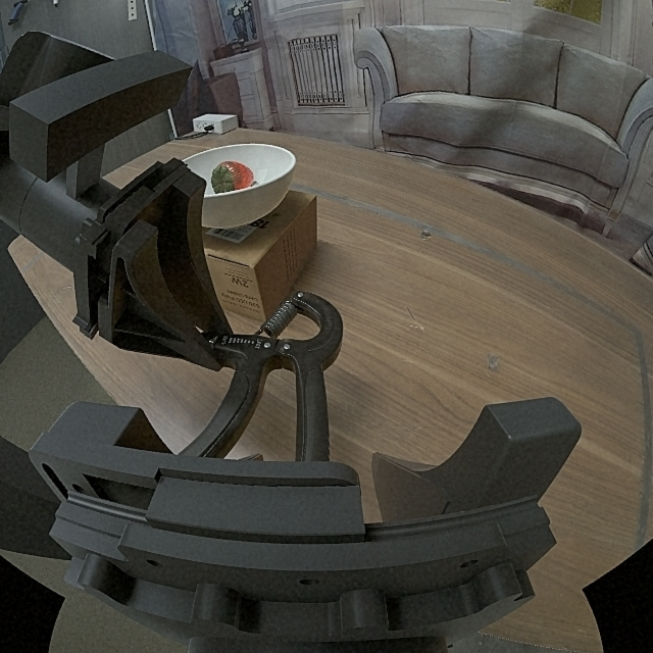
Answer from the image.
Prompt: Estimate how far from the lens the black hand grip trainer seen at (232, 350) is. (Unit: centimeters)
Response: about 21 cm

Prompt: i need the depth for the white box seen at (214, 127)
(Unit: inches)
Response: about 31 in

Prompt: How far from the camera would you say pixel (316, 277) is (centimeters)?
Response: about 41 cm

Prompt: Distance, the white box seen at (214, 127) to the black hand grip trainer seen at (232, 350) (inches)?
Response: about 35 in

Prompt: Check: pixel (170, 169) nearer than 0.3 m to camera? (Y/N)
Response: Y

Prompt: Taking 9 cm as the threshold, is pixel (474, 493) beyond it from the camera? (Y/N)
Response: N

